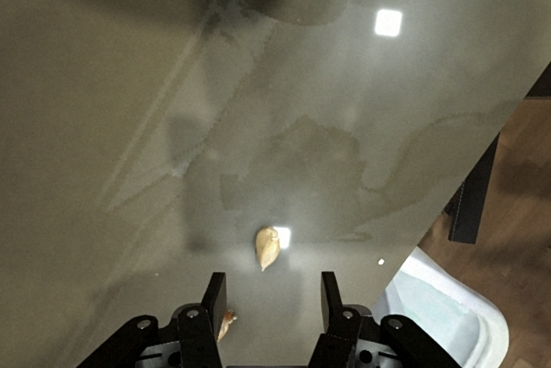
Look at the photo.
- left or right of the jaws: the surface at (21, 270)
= left
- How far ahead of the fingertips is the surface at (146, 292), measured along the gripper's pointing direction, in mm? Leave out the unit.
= 66
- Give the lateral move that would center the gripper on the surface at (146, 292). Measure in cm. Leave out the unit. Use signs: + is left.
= 10
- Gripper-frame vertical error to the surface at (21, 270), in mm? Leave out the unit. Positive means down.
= 23
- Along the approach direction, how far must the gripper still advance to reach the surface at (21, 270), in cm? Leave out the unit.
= 7
